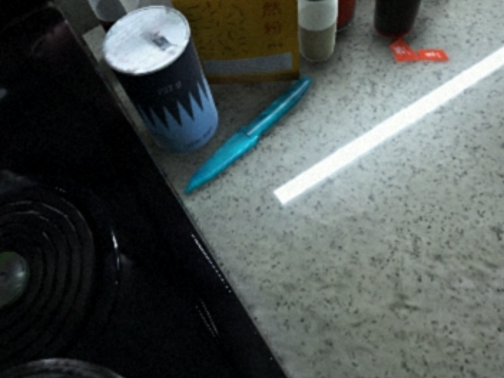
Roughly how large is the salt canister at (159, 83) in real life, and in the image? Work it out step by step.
True span ≈ 15.7 cm
Opposite edges: (135, 10), (182, 152)
Span in the image = √((182 − 135)² + (152 − 10)²) = 150 px
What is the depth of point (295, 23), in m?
0.436
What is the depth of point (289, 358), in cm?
36.0
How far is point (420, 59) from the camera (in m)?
0.481
